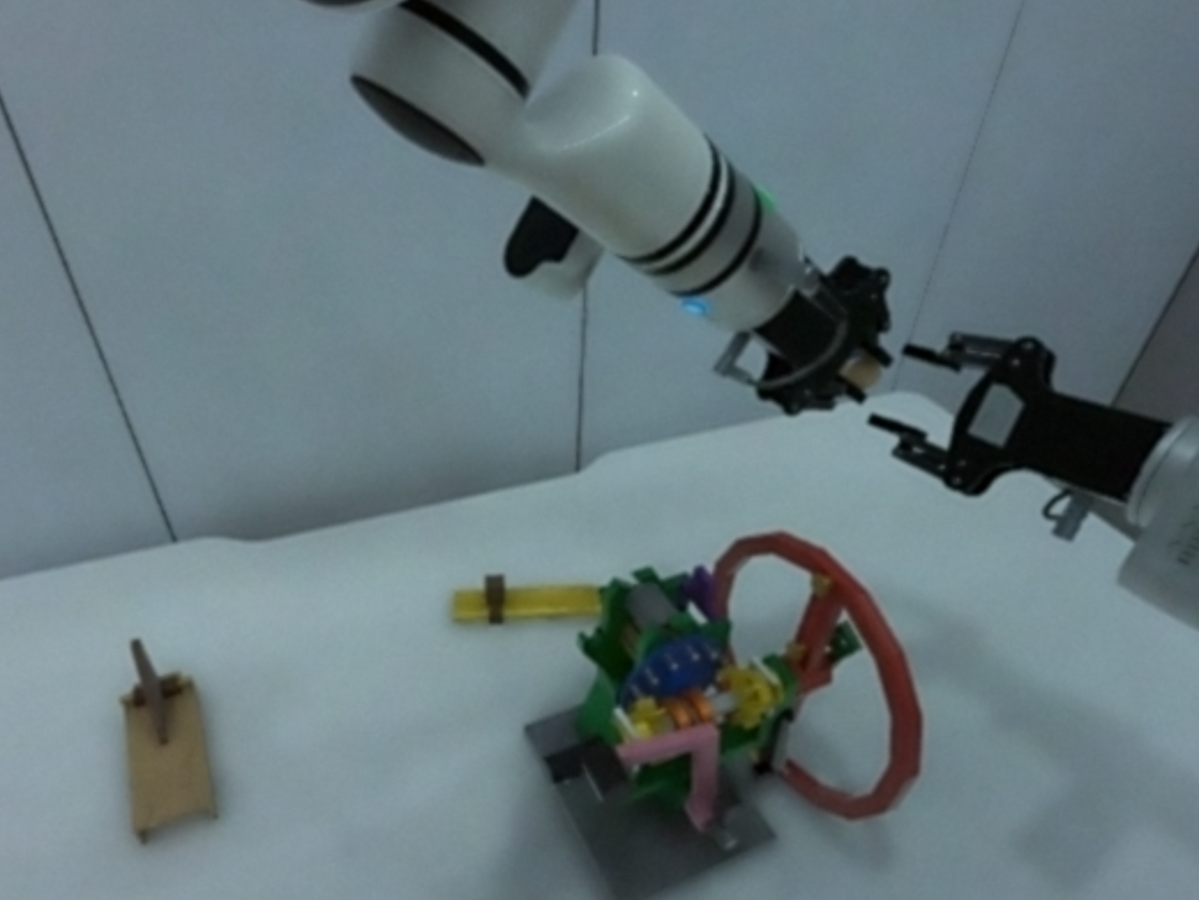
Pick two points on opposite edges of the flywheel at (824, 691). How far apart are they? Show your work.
True size ≈ 17.2 cm
Endpoints: (789, 533), (853, 821)
Apparent size = √((853 − 789)² + (821 − 533)²) = 295 px
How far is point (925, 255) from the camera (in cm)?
81.3
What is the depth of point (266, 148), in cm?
55.2
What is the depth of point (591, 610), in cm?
64.0
